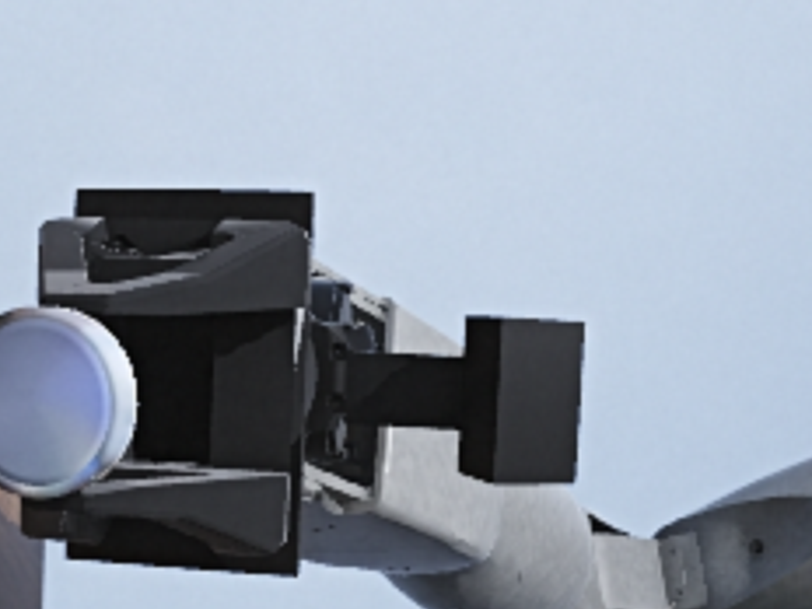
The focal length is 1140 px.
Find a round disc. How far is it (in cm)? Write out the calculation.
Location: (54, 421)
Endpoints: (43, 308), (43, 499)
Apparent span = 499 - 308 = 191 px
Physical span: about 3.5 cm
Distance = focal length * physical span / apparent span = 1140 * 3.5 / 191 = 20.9 cm
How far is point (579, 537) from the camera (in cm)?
61.5
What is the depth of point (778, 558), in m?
0.691
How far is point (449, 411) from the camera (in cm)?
30.8
